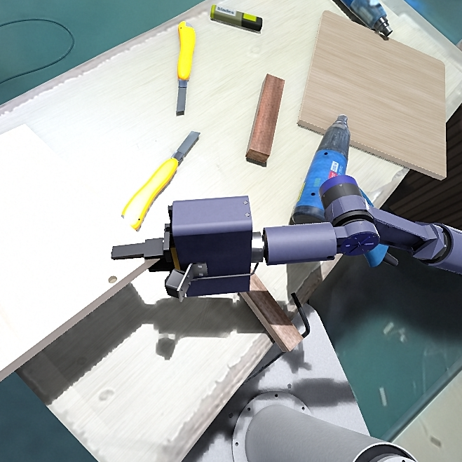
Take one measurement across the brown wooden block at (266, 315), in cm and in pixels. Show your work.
Real size ~ 3.9 cm
Edge pixels: (260, 321), (279, 306)
Size in the image = sqrt((279 - 260)**2 + (321 - 306)**2) = 24 px
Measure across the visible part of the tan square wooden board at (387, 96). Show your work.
Real size ~ 35.1 cm
Edge pixels: (309, 65), (445, 119)
Size in the image = sqrt((445 - 309)**2 + (119 - 65)**2) = 146 px
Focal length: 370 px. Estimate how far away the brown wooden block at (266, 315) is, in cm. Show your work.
Depth = focal length * real size / size in the image = 370 * 3.9 / 24 = 60.1 cm
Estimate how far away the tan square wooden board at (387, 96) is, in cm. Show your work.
Depth = focal length * real size / size in the image = 370 * 35.1 / 146 = 89.0 cm
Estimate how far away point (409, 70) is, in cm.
90.7
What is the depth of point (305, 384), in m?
1.09
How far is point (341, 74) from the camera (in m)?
0.84
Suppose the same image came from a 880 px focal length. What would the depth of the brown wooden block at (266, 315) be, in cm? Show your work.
Depth = focal length * real size / size in the image = 880 * 3.9 / 24 = 143.0 cm
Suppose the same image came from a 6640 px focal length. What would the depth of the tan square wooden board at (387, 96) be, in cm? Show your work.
Depth = focal length * real size / size in the image = 6640 * 35.1 / 146 = 1596.3 cm
